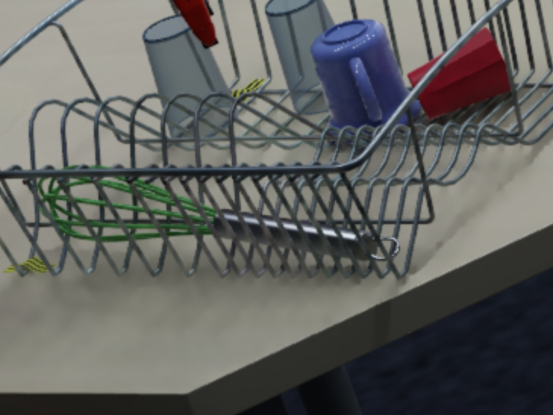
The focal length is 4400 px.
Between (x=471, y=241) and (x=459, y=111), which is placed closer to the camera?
(x=471, y=241)

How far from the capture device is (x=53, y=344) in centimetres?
252.2

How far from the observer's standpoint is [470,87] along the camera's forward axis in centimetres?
260.6

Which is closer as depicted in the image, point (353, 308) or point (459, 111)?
point (353, 308)

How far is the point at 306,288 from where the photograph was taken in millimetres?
2479

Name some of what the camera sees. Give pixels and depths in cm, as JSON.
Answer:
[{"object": "metal dish rack", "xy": [147, 171], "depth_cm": 245.9}]

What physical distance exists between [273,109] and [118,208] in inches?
8.29

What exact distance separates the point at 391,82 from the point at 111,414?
0.307 m

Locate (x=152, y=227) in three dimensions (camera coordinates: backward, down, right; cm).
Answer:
(-254.0, 1.2, -7.2)

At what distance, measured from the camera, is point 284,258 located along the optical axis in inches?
97.97

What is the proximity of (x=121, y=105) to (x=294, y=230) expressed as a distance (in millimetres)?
364

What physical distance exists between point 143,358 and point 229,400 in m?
0.072

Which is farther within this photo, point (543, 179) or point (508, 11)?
point (508, 11)

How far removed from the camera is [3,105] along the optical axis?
2.891 meters

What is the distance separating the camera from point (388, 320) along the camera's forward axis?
7.990ft

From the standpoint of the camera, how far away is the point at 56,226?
8.436ft

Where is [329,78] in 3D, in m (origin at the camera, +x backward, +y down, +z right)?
(-2.623, -0.077, 0.032)

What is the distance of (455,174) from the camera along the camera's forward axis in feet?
8.380
